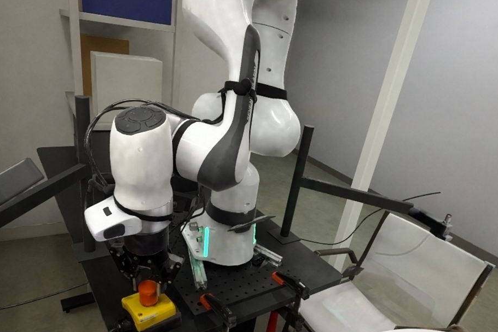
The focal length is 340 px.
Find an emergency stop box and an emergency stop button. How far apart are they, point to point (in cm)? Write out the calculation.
Emergency stop box: pixel (158, 320), depth ~ 65.9 cm
Emergency stop button: pixel (149, 291), depth ~ 64.2 cm
Offset across the image ~ 6.0 cm
Depth offset = 65.9 - 64.2 = 1.7 cm
Total distance = sqrt(offset across the image**2 + depth offset**2) = sqrt(6.0**2 + 1.7**2) = 6.2 cm
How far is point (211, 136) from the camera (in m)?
0.52
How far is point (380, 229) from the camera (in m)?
1.52
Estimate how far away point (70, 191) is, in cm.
115.0
